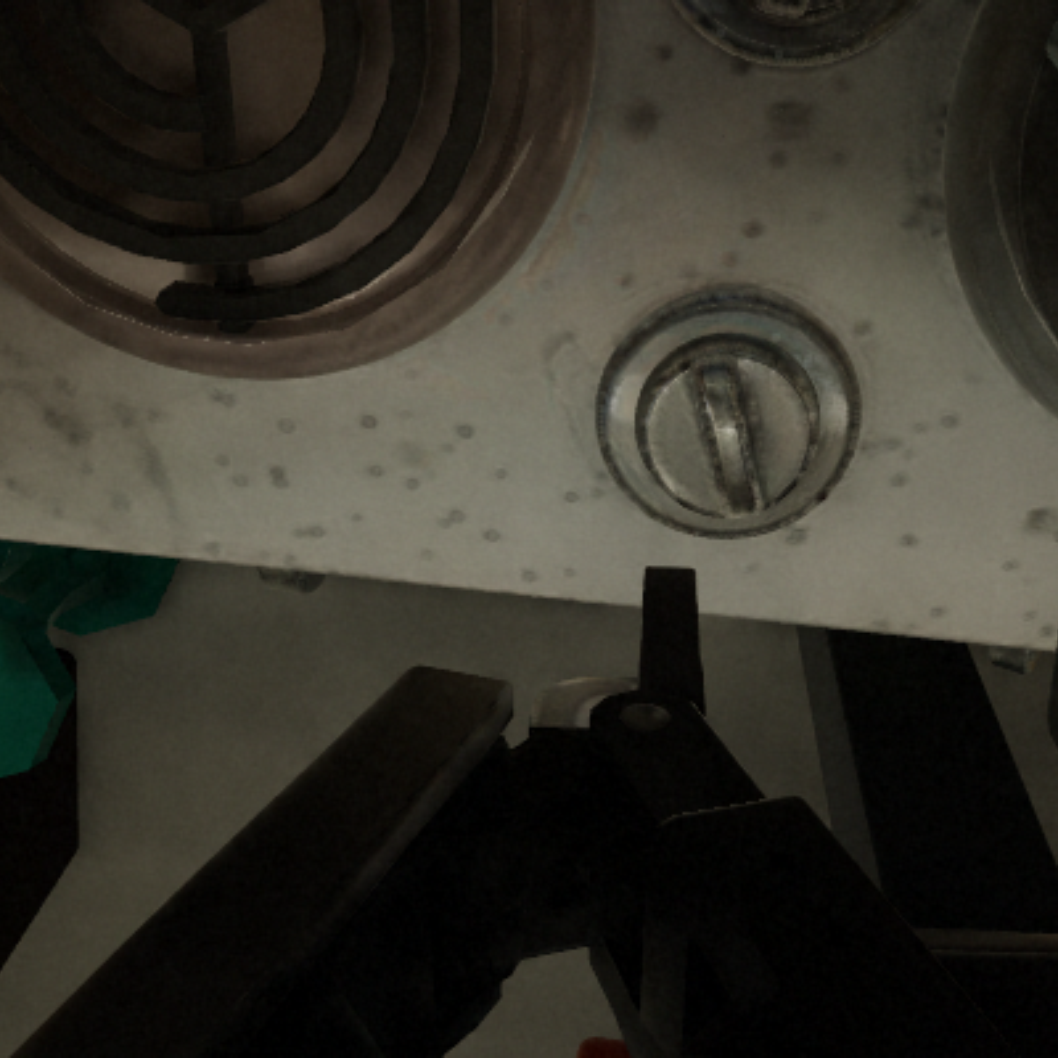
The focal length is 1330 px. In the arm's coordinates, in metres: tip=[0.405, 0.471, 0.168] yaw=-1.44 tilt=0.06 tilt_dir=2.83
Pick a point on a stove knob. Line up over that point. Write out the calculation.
Stove knob: pixel (752, 432)
Where the gripper would land: (805, 394)
Gap right in the image ≈ -0.010 m
Gap up in the image ≈ -0.008 m
Image right, in the arm's axes = (cos(yaw), sin(yaw)) = (cos(-1.44), sin(-1.44)) = (0.130, -0.991)
Image up, in the arm's axes = (-sin(yaw), cos(yaw)) = (0.991, 0.130)
Move = gap right × image right + gap up × image up = -0.010 × (0.130, -0.991) + (-0.008) × (0.991, 0.130) = (-0.009, 0.009) m
New position = tip + move = (0.405, 0.471) + (-0.009, 0.009) = (0.396, 0.480) m
Length of the move = √((-0.009)² + 0.009²) = 0.013 m
Already lined up (within 0.02 m)? 0.013 < 0.02, so yes
